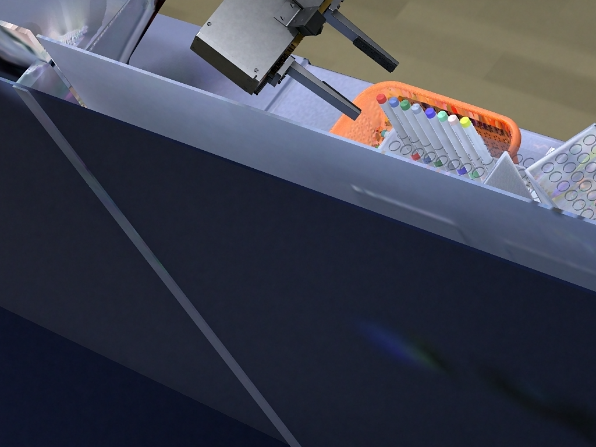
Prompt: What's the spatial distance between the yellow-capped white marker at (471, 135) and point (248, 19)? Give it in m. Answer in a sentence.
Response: Taking depth into account, the yellow-capped white marker at (471, 135) and point (248, 19) are 0.26 metres apart.

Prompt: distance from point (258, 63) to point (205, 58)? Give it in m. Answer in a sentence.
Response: Measured in 3D, the distance from point (258, 63) to point (205, 58) is 0.07 metres.

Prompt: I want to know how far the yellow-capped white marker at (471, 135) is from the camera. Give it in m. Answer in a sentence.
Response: The depth of the yellow-capped white marker at (471, 135) is 2.15 metres.

